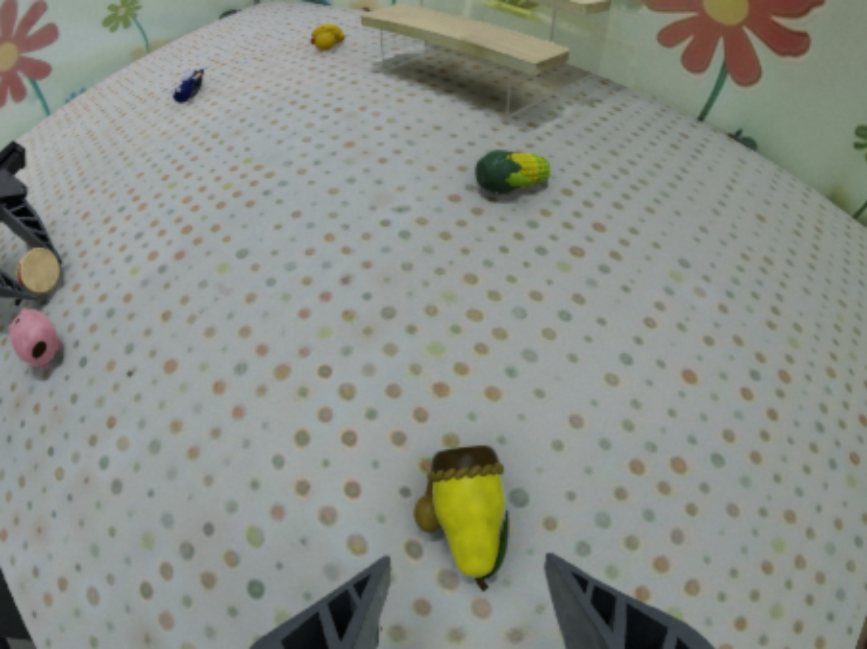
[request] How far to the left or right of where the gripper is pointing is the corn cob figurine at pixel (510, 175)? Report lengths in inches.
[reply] 1.4 inches to the right
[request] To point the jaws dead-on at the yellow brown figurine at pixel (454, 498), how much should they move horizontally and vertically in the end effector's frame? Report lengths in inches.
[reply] 0.1 inches to the left; 0.7 inches down
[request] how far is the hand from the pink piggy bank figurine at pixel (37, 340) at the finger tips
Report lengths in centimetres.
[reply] 27.2 centimetres
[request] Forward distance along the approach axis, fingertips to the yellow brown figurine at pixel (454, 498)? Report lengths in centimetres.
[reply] 5.7 centimetres
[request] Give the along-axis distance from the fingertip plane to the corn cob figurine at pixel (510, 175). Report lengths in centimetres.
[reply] 20.0 centimetres
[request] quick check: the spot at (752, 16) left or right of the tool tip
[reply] right
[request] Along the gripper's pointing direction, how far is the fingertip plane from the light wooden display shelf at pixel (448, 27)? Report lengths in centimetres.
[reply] 29.6 centimetres
